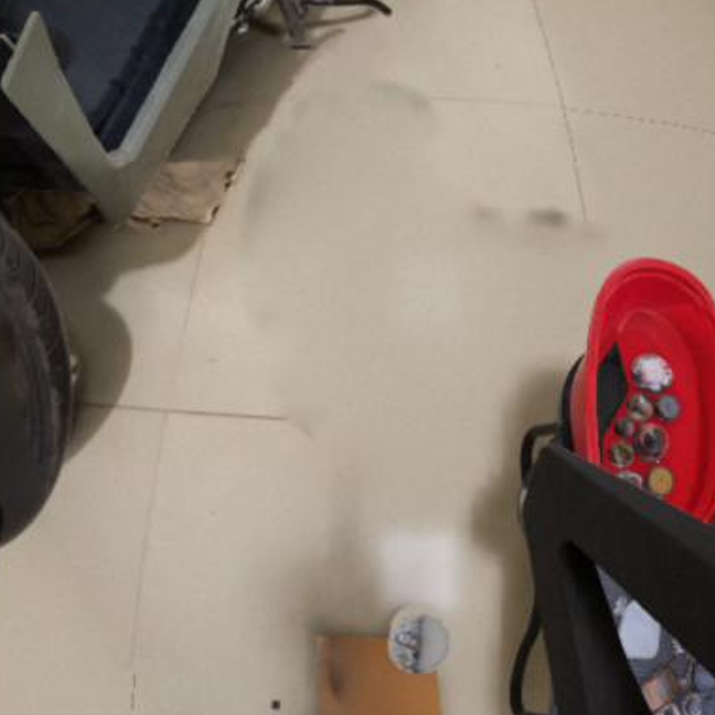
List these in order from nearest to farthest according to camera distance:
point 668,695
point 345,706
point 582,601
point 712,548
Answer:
point 712,548, point 582,601, point 668,695, point 345,706

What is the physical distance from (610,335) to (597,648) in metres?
0.42

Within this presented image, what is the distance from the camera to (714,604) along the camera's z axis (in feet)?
0.13

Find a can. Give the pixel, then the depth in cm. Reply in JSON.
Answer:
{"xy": [426, 651], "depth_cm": 49.3}

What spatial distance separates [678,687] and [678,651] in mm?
30

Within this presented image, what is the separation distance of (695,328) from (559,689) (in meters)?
0.43

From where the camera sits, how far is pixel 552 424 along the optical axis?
0.61m

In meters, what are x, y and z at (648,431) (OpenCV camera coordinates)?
(0.231, 0.057, 0.400)

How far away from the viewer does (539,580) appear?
78mm

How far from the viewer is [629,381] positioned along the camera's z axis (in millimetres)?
424

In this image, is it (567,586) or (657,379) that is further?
(657,379)

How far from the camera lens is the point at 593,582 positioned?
70 millimetres

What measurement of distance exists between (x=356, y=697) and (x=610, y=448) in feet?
1.39

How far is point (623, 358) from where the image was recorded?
43.2 cm

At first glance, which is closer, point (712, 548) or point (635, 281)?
point (712, 548)

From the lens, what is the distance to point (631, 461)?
0.39 m

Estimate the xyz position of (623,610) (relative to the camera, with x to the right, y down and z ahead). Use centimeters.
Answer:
(21.5, 19.7, 37.8)

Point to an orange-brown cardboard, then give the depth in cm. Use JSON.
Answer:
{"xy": [382, 695], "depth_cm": 57.8}

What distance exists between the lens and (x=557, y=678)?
0.223 ft
